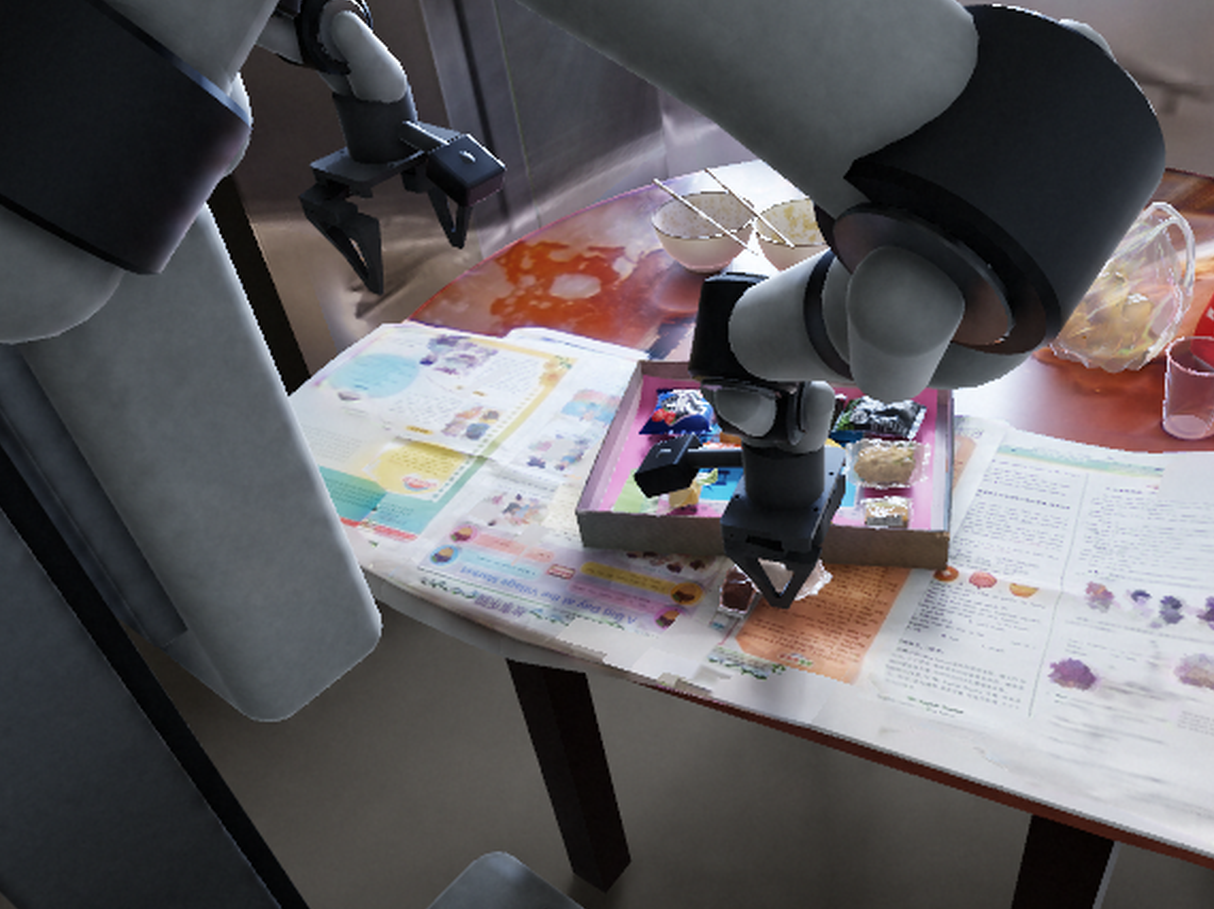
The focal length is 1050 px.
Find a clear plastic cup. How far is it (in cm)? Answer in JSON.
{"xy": [1212, 358], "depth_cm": 92.0}
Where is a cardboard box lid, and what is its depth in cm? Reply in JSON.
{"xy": [682, 537], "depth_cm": 86.7}
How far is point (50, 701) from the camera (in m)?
0.498
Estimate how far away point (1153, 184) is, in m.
0.307
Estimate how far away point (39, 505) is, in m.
0.469
